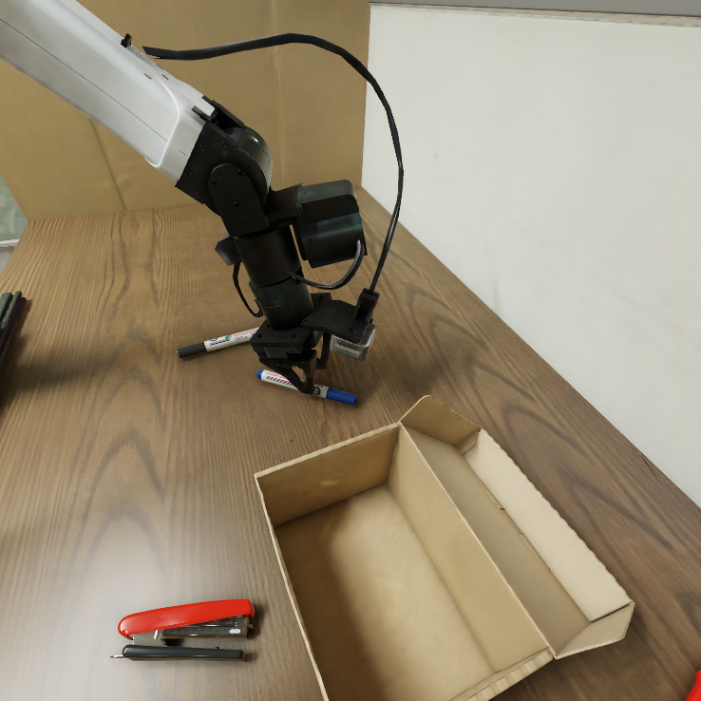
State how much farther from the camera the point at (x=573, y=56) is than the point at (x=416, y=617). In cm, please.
Approx. 15.2 cm

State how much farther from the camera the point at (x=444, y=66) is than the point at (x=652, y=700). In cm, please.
Approx. 39.8 cm

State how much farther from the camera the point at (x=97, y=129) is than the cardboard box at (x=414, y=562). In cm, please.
Approx. 47.4 cm

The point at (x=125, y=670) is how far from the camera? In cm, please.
Approx. 27.2 cm

